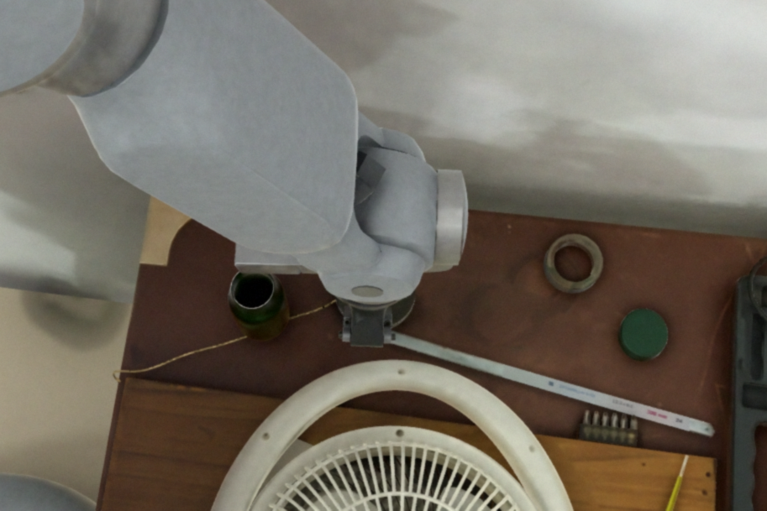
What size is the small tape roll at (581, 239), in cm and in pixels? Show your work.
Physical size ≈ 5.1 cm
Opposite edges: (551, 284), (593, 242)
Size in pixels = √((593 − 551)² + (284 − 242)²) = 59 px
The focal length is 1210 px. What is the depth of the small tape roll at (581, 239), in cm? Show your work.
Depth = focal length × physical size / size in pixels = 1210 × 5.1 / 59 = 104.6 cm
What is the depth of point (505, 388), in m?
1.02
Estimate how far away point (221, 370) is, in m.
1.03
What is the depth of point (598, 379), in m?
1.03
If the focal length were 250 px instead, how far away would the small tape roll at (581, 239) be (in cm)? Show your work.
Depth = focal length × physical size / size in pixels = 250 × 5.1 / 59 = 21.6 cm
